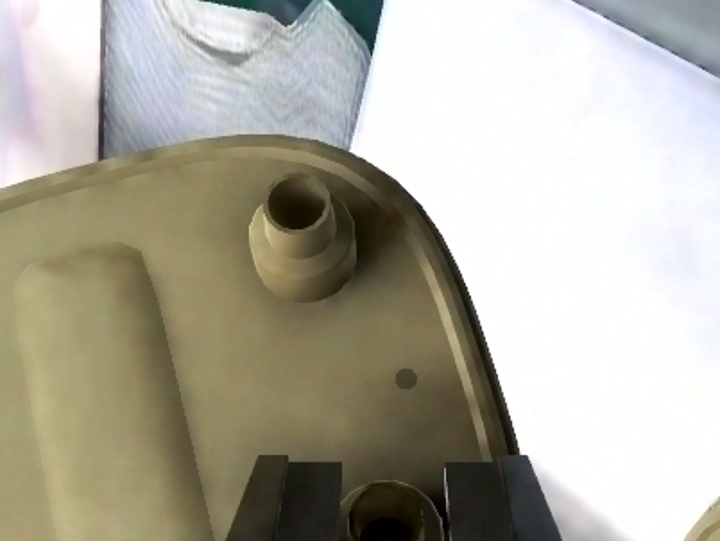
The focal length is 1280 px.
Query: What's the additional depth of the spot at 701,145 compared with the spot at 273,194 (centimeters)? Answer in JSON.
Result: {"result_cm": 12.1}
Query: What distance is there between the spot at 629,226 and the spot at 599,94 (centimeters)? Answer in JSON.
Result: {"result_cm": 3.6}
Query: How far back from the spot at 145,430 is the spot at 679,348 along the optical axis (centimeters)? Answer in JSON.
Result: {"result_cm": 12.8}
